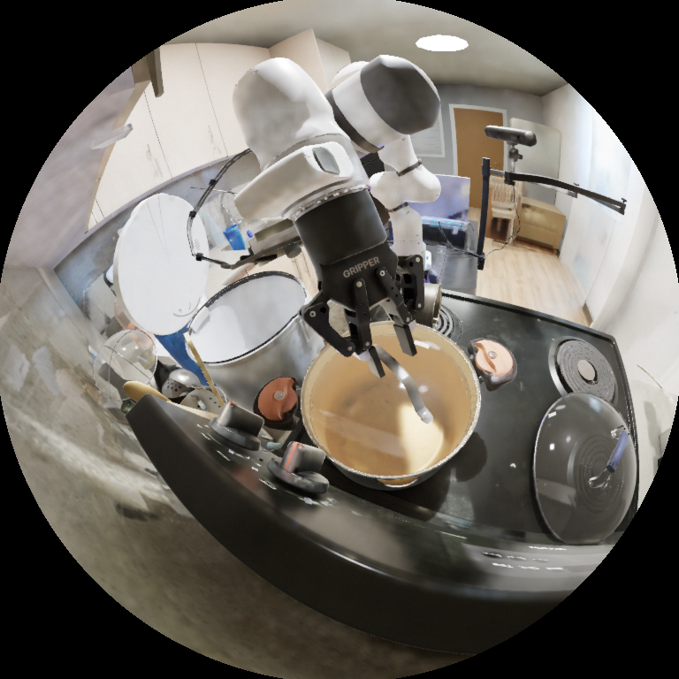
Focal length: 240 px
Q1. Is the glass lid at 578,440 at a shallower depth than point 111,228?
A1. Yes.

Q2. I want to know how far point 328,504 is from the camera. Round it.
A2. Approximately 14 centimeters.

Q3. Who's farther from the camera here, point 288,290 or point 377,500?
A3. Point 288,290.

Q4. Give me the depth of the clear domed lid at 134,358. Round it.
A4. Approximately 29 centimeters.

